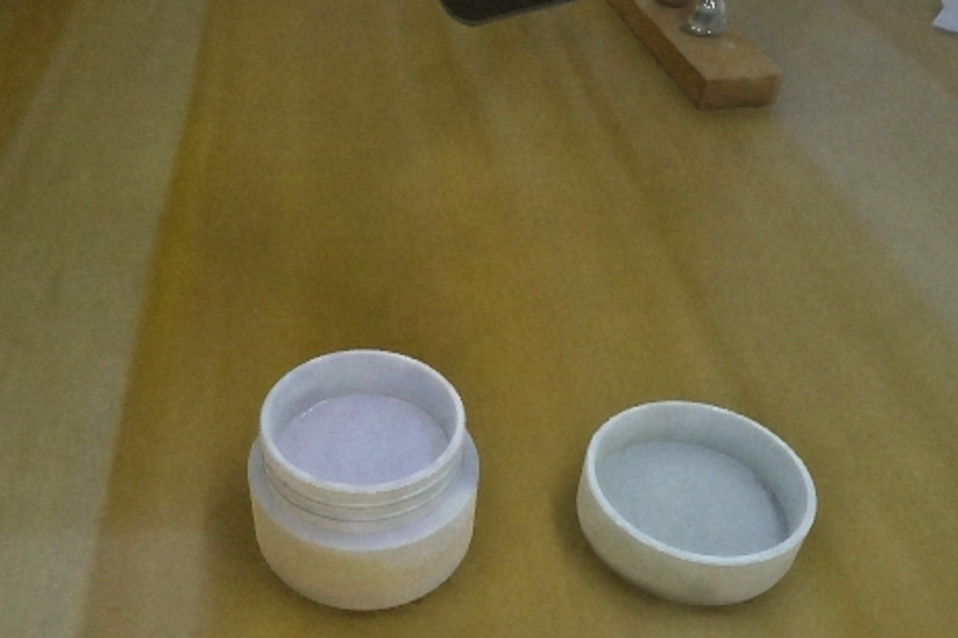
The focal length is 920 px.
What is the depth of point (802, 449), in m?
0.157
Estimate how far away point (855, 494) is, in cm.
14.9
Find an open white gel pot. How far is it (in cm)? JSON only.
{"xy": [329, 434], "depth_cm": 13.8}
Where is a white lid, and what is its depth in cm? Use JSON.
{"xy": [667, 473], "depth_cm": 14.8}
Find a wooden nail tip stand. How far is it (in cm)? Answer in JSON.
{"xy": [682, 54], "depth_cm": 25.1}
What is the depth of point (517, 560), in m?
0.141
